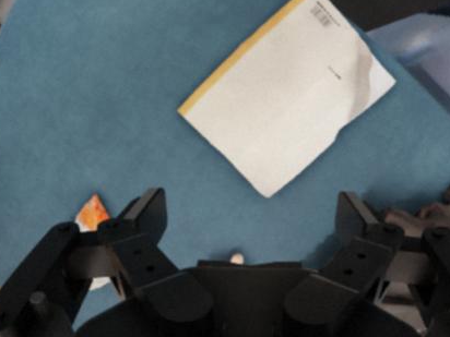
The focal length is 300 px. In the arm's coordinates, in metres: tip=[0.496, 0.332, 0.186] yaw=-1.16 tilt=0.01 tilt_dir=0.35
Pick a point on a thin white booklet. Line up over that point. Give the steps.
Thin white booklet: pixel (273, 129)
Where the gripper would land: (253, 134)
Offset right in the image ≈ 0.022 m
Offset up in the image ≈ 0.007 m
Image right, in the arm's axes = (cos(yaw), sin(yaw)) = (cos(-1.16), sin(-1.16)) = (0.399, -0.917)
Image up, in the arm's axes = (-sin(yaw), cos(yaw)) = (0.917, 0.399)
Move = offset right × image right + offset up × image up = 0.022 × (0.399, -0.917) + 0.007 × (0.917, 0.399) = (0.015, -0.017) m
New position = tip + move = (0.496, 0.332) + (0.015, -0.017) = (0.511, 0.315) m
Distance to move = √(0.015² + (-0.017)²) = 0.023 m
Lined up already (within 0.02 m)? 0.023 ≥ 0.02, so no
